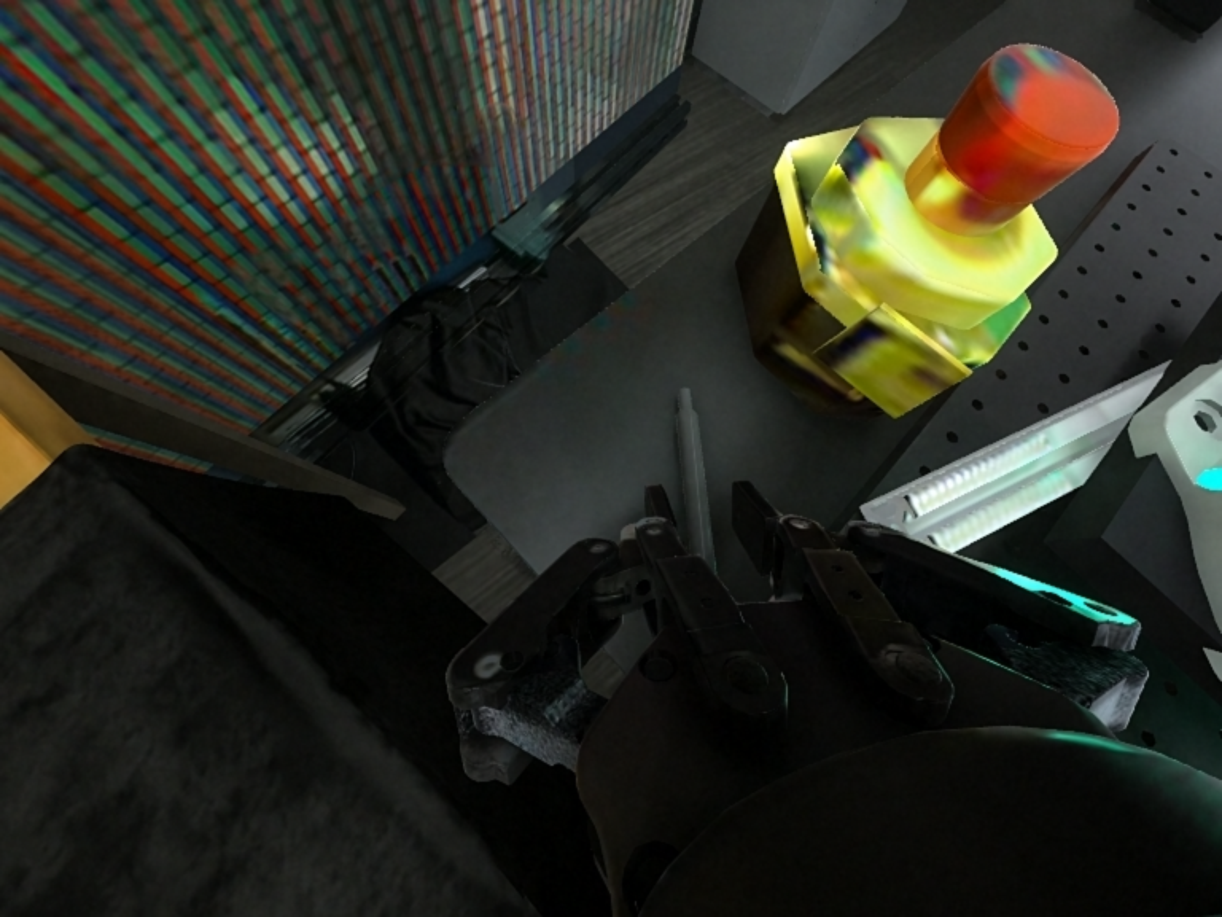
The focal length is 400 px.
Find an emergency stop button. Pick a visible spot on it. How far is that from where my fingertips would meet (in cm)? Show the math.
Where the fingertips would meet: pixel (699, 508), depth ~ 17.0 cm
Emergency stop button: pixel (920, 225), depth ~ 13.7 cm
Forward = object depth - fingertip depth = 13.7 - 17.0 = -3.3 cm
Right of the fingertips ~ 6.9 cm
Down from the fingertips ~ -10.0 cm
Straight-line distance = sqrt(forward**2 + right**2 + down**2) = sqrt((-3.3)**2 + 6.9**2 + (-10.0)**2) = 12.6 cm
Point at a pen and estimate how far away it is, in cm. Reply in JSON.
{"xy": [696, 542], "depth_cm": 17.1}
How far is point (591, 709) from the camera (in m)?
0.075
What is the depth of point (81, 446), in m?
0.176
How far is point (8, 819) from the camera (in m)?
0.139
